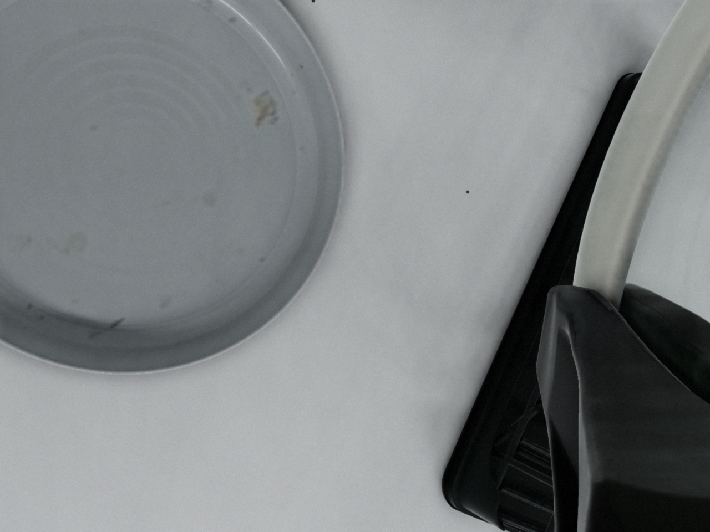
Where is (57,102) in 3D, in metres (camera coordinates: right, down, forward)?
(-0.123, -0.068, 0.262)

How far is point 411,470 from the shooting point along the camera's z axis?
1.177ft

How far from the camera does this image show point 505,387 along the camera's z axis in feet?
1.198

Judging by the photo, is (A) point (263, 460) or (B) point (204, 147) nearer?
(B) point (204, 147)

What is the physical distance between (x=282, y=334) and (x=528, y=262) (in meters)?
0.162

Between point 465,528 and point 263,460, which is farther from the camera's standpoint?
point 465,528

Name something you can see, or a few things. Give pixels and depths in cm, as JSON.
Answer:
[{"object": "black dish rack", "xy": [506, 461], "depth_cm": 34.5}]

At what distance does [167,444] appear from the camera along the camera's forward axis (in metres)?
0.296

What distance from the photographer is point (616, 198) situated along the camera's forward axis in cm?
10.7

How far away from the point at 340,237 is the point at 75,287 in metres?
0.128

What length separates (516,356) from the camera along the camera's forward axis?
0.370m

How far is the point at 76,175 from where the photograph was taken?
26.7 centimetres

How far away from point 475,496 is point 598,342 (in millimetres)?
281

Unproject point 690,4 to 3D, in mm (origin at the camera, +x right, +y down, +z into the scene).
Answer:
(55, -43, 103)

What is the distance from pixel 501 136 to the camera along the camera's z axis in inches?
14.58

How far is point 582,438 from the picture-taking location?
0.232 feet

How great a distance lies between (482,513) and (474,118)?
0.219m

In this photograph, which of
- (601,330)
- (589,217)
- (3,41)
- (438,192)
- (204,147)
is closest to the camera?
(601,330)
